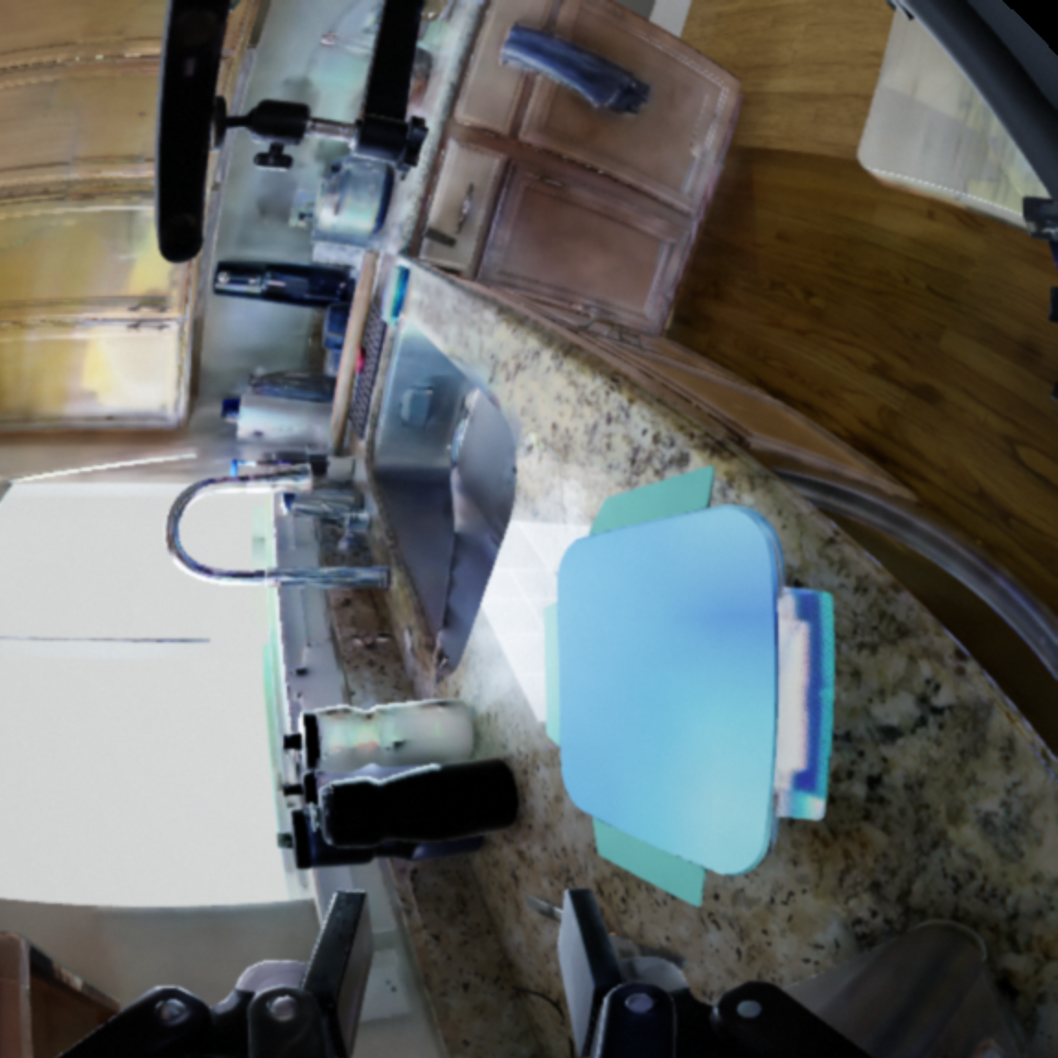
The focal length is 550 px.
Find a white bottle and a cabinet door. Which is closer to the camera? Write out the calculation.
White bottle: pixel (422, 740), depth ~ 63.8 cm
Cabinet door: pixel (87, 120), depth ~ 79.4 cm
Comparison: 63.8 < 79.4
Closer to the camera: white bottle
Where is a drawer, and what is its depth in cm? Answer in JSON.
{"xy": [446, 232], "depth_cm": 110.2}
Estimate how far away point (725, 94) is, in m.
0.960
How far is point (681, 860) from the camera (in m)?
0.246
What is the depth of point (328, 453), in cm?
150.6
